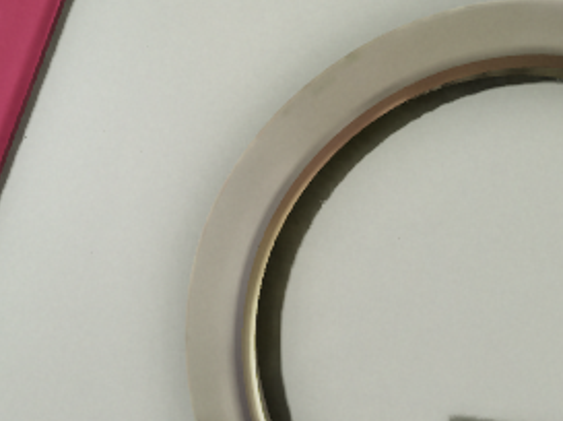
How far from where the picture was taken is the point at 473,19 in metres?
0.122

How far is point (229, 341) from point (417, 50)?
0.163 feet

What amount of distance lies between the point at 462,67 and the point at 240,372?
0.178 ft

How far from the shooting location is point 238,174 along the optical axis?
122 millimetres

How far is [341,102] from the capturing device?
122mm

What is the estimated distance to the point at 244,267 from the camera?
0.402 ft

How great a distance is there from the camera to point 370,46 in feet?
0.399

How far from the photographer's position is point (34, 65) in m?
0.128

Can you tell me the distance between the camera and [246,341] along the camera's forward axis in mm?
122

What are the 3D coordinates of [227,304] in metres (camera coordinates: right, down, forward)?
(-0.008, 0.014, 0.123)

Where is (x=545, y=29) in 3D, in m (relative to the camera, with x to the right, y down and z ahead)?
(0.038, -0.026, 0.122)

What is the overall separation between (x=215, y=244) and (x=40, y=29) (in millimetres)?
42

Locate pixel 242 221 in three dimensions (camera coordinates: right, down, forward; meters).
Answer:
(-0.006, 0.002, 0.122)

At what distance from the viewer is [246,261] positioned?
0.122m

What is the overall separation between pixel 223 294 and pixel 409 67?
1.66 inches

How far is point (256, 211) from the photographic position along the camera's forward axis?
0.122 m
